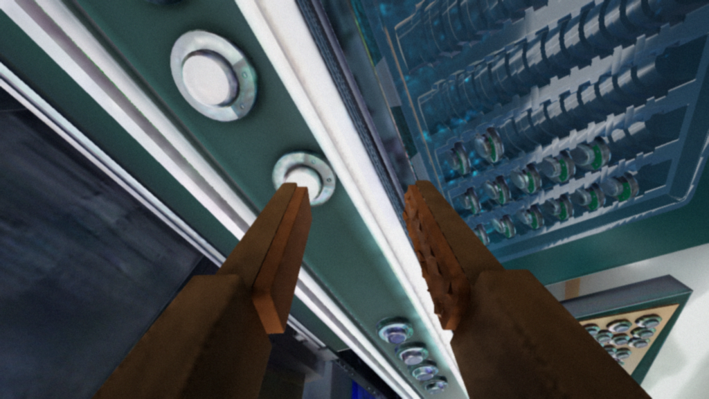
Looking through the camera, the round stepped disc @ [458, 152] is about 0.176 m away.
Between pixel [15, 269] and pixel [619, 343], the lens is nearest to pixel [15, 269].
From where the picture was taken, pixel [243, 245] is about 0.041 m away.
The estimated depth of pixel [289, 303] from the camera is 0.043 m.
